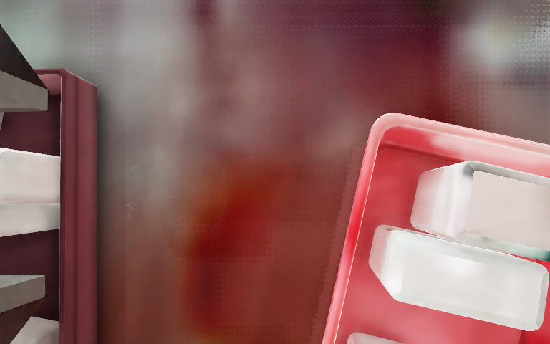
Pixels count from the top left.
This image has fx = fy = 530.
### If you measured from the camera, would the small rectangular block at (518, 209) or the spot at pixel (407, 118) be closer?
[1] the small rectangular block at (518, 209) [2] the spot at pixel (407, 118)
[1]

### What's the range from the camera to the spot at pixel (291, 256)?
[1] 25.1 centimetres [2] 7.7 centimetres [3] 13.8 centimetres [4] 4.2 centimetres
[1]

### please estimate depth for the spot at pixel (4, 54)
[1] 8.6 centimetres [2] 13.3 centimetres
[2]

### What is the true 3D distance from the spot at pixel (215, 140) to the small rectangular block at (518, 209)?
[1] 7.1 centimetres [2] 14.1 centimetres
[2]

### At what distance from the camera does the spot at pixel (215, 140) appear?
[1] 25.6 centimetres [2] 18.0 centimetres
[1]

